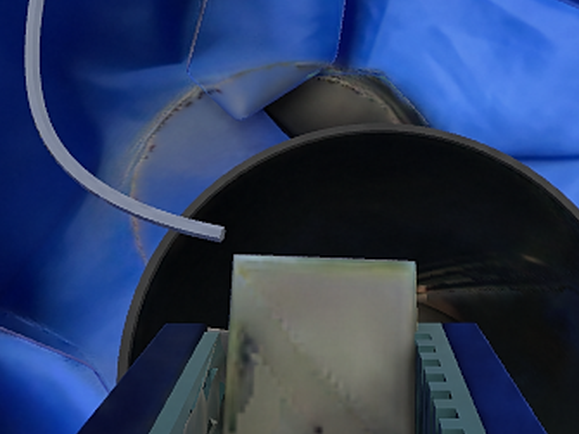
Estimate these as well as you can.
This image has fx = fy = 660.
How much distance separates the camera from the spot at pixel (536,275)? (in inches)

6.9

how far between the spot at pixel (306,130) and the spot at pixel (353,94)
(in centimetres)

2.8

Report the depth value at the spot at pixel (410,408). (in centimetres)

8.6

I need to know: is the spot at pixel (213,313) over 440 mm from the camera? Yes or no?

No.

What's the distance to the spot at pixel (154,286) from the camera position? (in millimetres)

151

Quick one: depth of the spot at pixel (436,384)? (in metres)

0.072

